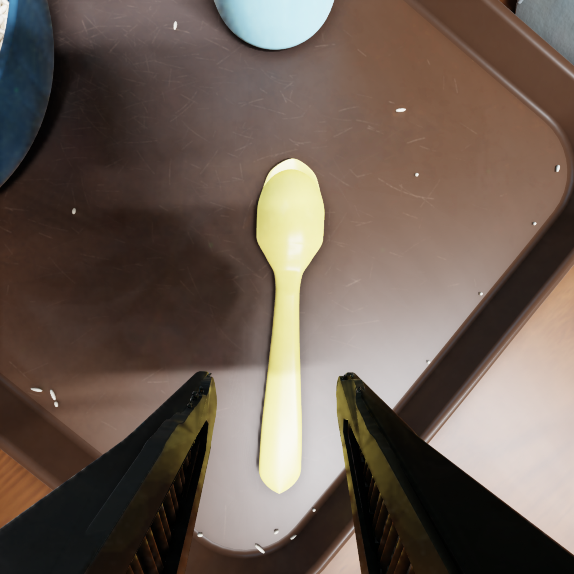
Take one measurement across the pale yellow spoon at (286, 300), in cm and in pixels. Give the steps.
True size: about 16.3 cm
Edges: (279, 493), (292, 158)
Apparent size = sqrt((292 - 279)^2 + (493 - 158)^2) = 335 px
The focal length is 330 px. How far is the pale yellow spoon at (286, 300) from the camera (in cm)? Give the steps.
Distance from the camera = focal length * true size / apparent size = 330 * 16.3 / 335 = 16.1 cm
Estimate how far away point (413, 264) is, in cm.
16.5
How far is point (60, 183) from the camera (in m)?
0.161
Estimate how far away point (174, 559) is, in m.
0.068
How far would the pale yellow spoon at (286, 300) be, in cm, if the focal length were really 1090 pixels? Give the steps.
Distance from the camera = focal length * true size / apparent size = 1090 * 16.3 / 335 = 53.0 cm
